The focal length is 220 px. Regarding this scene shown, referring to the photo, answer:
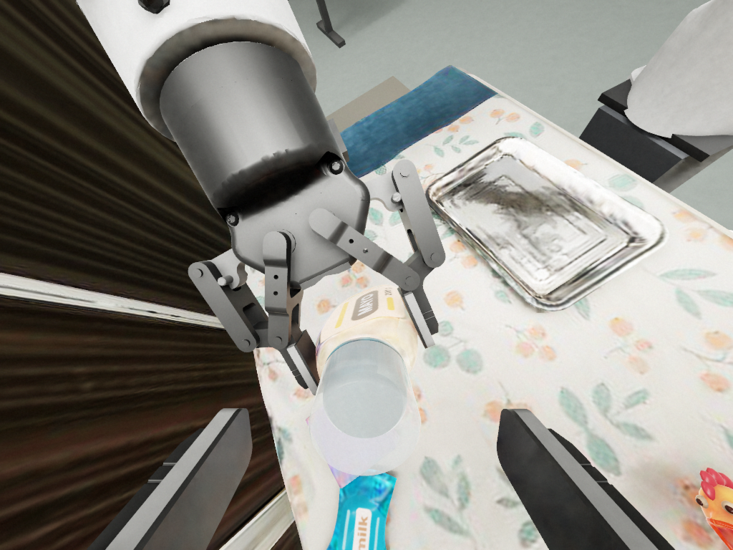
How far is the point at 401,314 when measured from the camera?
0.139 meters

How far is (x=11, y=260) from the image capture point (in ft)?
1.209

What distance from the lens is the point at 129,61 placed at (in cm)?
8.2

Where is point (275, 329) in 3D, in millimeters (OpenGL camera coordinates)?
(-53, -32, -129)

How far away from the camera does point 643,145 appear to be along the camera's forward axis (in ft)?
1.091

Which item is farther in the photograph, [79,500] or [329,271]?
[79,500]

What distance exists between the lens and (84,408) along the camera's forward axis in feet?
1.098

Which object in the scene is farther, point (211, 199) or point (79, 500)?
point (79, 500)

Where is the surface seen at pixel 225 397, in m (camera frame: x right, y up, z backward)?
(-0.349, -0.304, -0.547)

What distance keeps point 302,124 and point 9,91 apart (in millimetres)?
629

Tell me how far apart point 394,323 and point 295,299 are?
0.062 m

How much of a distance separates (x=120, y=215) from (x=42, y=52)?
0.874 ft

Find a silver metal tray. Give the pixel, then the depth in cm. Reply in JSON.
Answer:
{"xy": [505, 199], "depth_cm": 34.3}

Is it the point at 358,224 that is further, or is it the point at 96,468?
the point at 96,468

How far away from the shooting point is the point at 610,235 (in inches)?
11.31

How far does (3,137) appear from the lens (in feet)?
1.141

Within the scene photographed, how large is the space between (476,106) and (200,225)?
2.472 ft

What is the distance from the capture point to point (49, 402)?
31.1 centimetres
